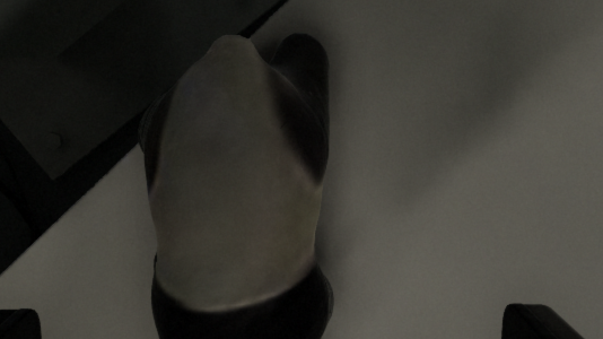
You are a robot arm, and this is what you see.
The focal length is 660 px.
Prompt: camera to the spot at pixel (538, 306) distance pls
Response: ~9.4 cm

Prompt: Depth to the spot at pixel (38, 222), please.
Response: ~92.3 cm

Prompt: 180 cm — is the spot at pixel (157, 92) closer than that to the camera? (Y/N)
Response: Y

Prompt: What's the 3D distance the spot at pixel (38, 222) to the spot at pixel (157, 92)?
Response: ~25.6 cm

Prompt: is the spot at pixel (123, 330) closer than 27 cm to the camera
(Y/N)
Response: Y

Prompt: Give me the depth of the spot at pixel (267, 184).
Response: ~10.8 cm

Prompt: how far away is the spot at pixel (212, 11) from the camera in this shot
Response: ~86.4 cm

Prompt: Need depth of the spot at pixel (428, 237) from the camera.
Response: ~15.3 cm

